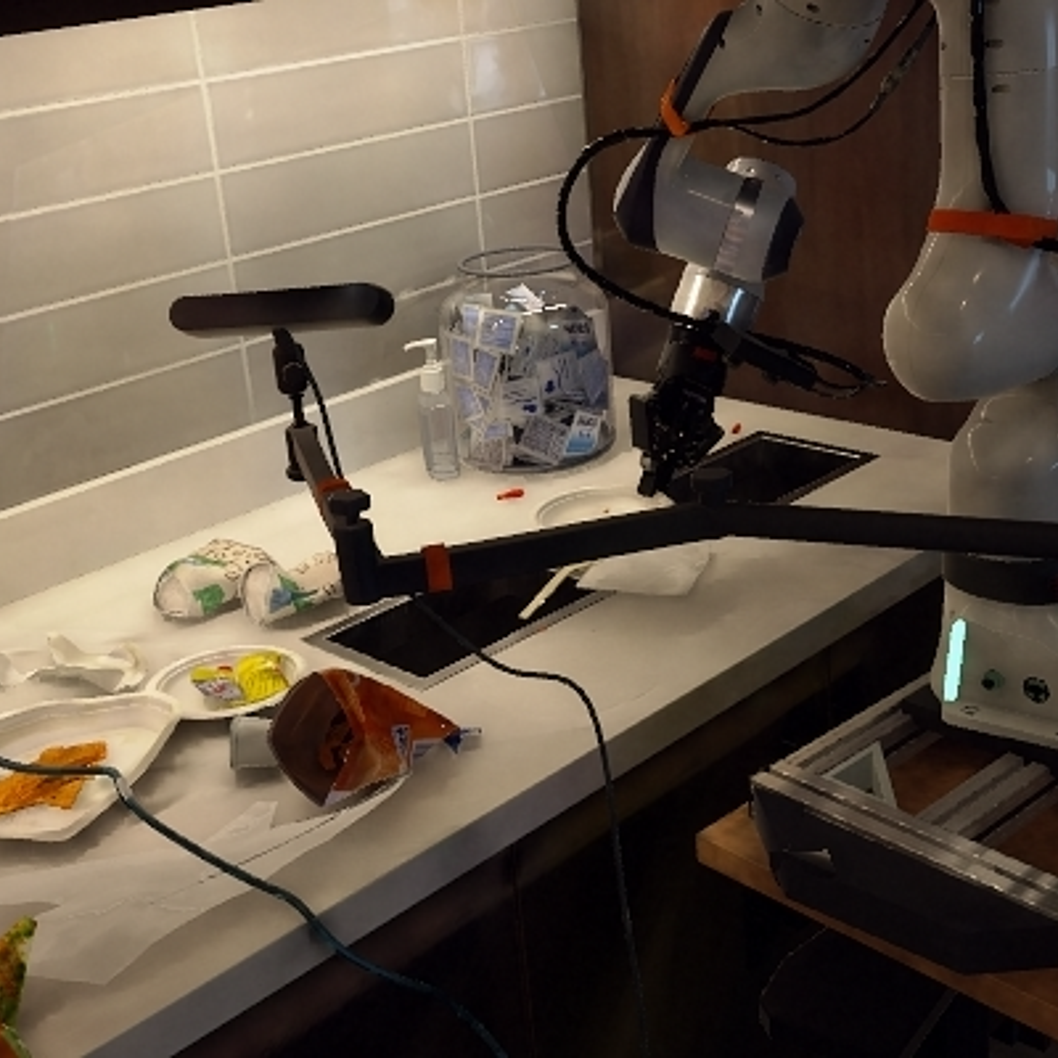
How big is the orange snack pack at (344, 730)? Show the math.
Real size ≈ 11.8 cm
Endpoints: (285, 773), (399, 691)
Size in pixels = √((399 − 285)² + (773 − 691)²) = 140 px
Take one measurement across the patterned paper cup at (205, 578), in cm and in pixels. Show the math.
Real size ≈ 12.9 cm
Endpoints: (156, 606), (263, 548)
Size in pixels = √((263 − 156)² + (606 − 548)²) = 122 px
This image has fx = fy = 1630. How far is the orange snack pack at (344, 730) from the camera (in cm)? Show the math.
Depth = focal length × real size / size in pixels = 1630 × 11.8 / 140 = 137.4 cm
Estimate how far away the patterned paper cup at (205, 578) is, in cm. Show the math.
Depth = focal length × real size / size in pixels = 1630 × 12.9 / 122 = 172.4 cm
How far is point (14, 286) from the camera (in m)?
1.732
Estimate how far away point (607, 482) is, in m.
1.998
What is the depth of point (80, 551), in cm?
183.5
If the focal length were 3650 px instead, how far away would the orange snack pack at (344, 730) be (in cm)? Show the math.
Depth = focal length × real size / size in pixels = 3650 × 11.8 / 140 = 307.6 cm
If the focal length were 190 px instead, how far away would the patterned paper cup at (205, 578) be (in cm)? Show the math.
Depth = focal length × real size / size in pixels = 190 × 12.9 / 122 = 20.1 cm
